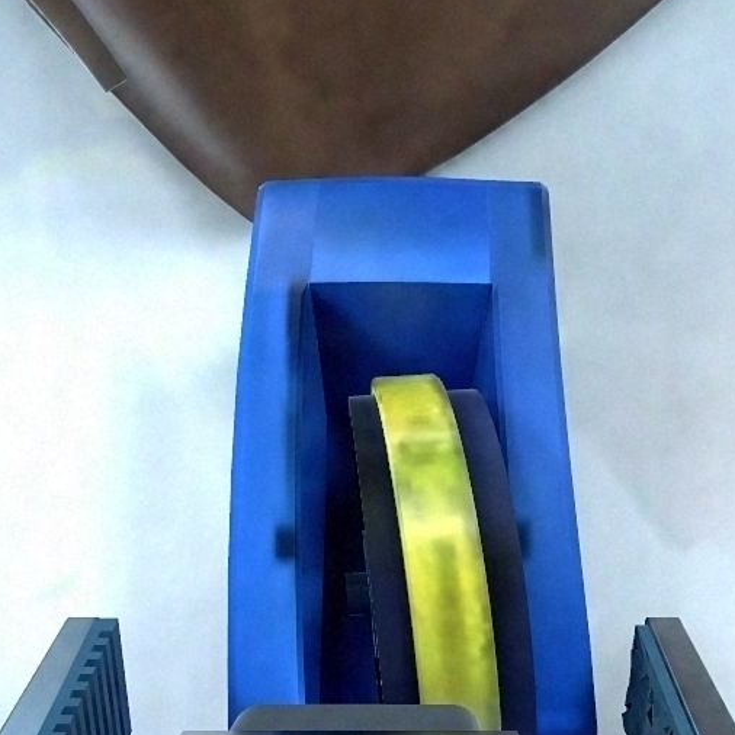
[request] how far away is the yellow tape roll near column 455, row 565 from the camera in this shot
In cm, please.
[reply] about 15.0 cm
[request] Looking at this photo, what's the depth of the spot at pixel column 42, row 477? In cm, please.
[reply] about 26.8 cm
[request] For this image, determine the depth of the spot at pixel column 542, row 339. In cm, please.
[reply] about 18.5 cm
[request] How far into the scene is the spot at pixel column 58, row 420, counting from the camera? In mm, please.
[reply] about 274 mm
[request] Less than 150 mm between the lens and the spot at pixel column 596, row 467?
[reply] nope
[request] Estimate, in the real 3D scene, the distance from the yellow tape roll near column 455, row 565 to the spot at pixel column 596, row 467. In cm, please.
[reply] about 12.4 cm
